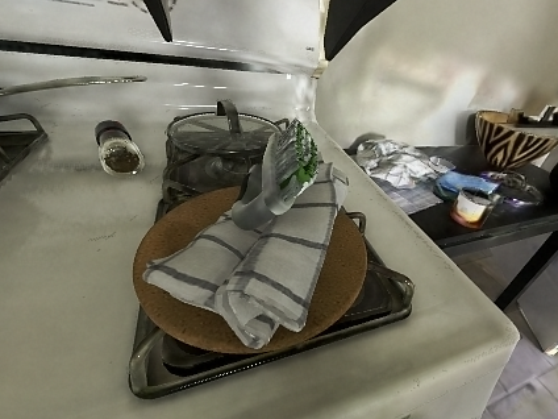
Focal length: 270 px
How far is the scrub brush at pixel (x=258, y=189) located from the surface at (x=350, y=413)?
A: 16.4 centimetres
B: 3.4 centimetres
C: 9.7 centimetres
D: 5.8 centimetres
A

Who's closer to the camera, the surface at (x=350, y=413) or the grate at pixel (x=379, y=268)?
A: the grate at pixel (x=379, y=268)
B: the surface at (x=350, y=413)
B

In this photo, does the zebra striped bowl at pixel (x=529, y=150) lie less than 45 centimetres from the point the shot was taken from?
A: Yes
B: No
B

Work out which of the small cup at pixel (x=470, y=208) and the glass pot lid at pixel (x=240, y=137) is closer to the camera.
A: the small cup
B: the glass pot lid
B

At what distance from the camera does the spice grinder jar at pixel (x=120, y=146) appear?
A: 74.2 centimetres
B: 37.1 centimetres
B

The zebra striped bowl at pixel (x=529, y=150) to the surface at (x=108, y=349), how far?
A: 36.9 centimetres
B: 115.3 centimetres
C: 65.3 centimetres
D: 203.7 centimetres
B

Could you estimate how much farther the surface at (x=419, y=418) is from the camera than the white checked kitchen towel at pixel (x=245, y=264)?
A: 51.3 centimetres
B: 5.7 centimetres
C: 11.8 centimetres
D: 24.6 centimetres
B

What's the distance from my viewpoint to the scrub brush at pixel (x=258, y=189)?
A: 96.3 centimetres
B: 21.9 centimetres
C: 45.9 centimetres
D: 202.1 centimetres
B

